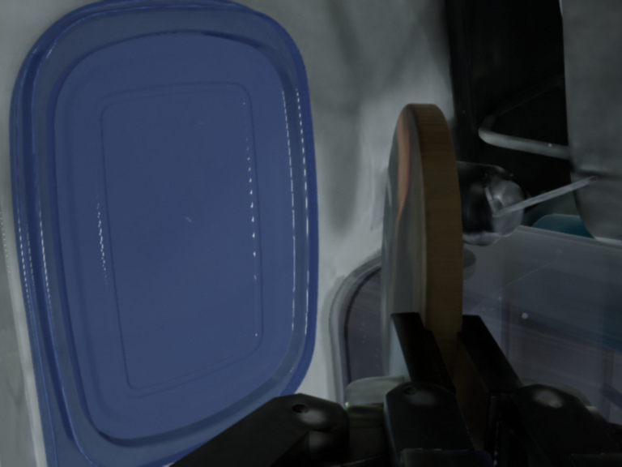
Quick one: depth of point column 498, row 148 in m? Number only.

0.382

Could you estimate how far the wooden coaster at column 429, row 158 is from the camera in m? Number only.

0.165

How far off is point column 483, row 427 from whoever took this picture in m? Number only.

0.133

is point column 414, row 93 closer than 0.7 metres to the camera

yes

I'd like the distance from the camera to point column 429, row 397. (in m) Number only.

0.123

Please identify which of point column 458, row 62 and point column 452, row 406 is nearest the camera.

point column 452, row 406

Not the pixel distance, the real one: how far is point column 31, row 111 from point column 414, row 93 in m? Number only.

0.179

